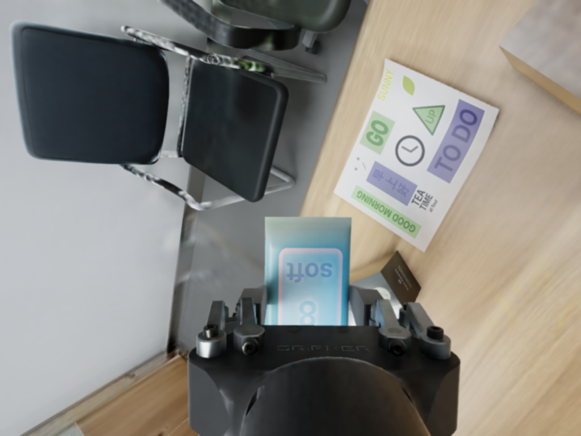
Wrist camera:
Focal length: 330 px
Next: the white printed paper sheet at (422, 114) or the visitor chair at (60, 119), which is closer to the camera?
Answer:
The white printed paper sheet
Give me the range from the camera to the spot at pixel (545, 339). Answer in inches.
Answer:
14.8 inches
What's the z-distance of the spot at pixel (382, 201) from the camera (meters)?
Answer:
0.449 meters
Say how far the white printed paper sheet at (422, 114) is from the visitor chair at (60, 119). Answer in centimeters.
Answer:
102.2 centimeters
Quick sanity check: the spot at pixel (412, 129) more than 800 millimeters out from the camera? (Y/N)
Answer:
N
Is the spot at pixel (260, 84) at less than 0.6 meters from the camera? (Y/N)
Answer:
N
